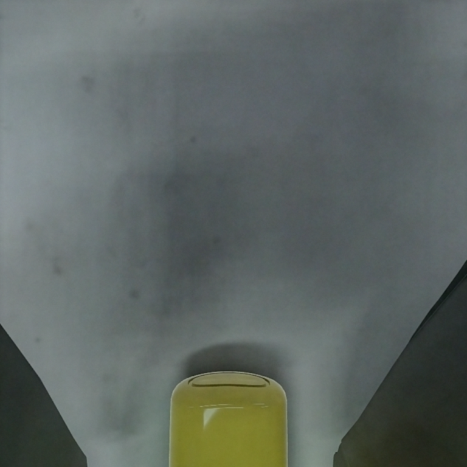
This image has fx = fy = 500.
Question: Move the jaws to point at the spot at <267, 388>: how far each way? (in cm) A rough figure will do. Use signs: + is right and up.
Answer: 1, 1

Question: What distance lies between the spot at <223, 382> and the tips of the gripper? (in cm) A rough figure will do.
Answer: 1

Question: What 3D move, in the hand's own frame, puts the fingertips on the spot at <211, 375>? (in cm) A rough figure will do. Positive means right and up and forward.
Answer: 0, 1, 1

